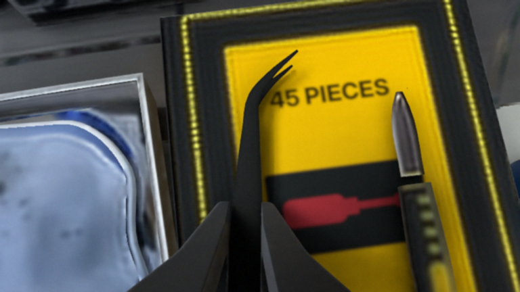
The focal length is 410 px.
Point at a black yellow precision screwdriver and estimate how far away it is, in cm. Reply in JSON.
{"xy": [430, 227], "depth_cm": 11.7}
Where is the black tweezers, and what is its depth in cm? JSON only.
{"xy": [240, 222], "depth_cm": 11.0}
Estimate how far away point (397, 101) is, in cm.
12.8
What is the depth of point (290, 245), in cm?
8.2
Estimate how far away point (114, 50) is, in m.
0.176
